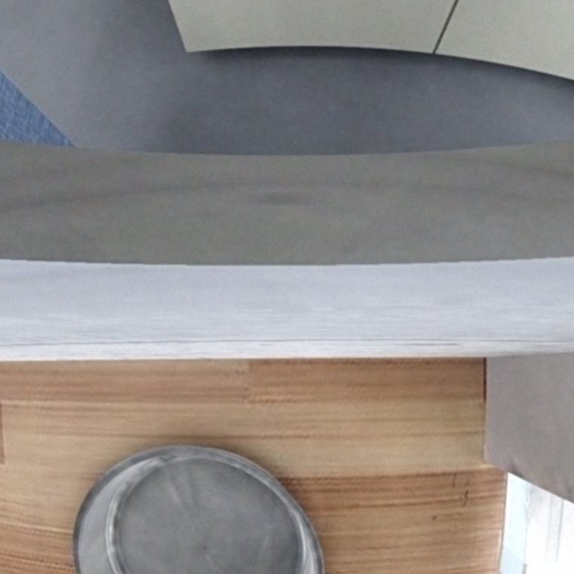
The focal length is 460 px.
Prompt: Looking at this photo, what's the depth of the silver metal pan at (x=228, y=557) (cm)? Roughly is fine.
Response: 17

Prompt: So how far away from us is the point at (x=525, y=33) in this picture (cm)? Roughly is fine.
Response: 65

Prompt: Now find how far the point at (x=463, y=72) is from the silver metal pan at (x=228, y=557). Use cm. Roughly is fine.
Response: 91

Prompt: For the log: distance between the point at (x=166, y=142) and the point at (x=472, y=137) (cm)? Roughly is fine.
Response: 55

Prompt: Which of the two, the point at (x=169, y=534) or the point at (x=166, y=142), is further from the camera?
Response: point at (x=166, y=142)

Prompt: Quick one: depth of the point at (x=50, y=74) (cm)? Roughly is fine.
Response: 82

Prompt: What's the length of the vector from the point at (x=151, y=2) to the point at (x=50, y=74) (cm)? Roughly is fine.
Response: 26

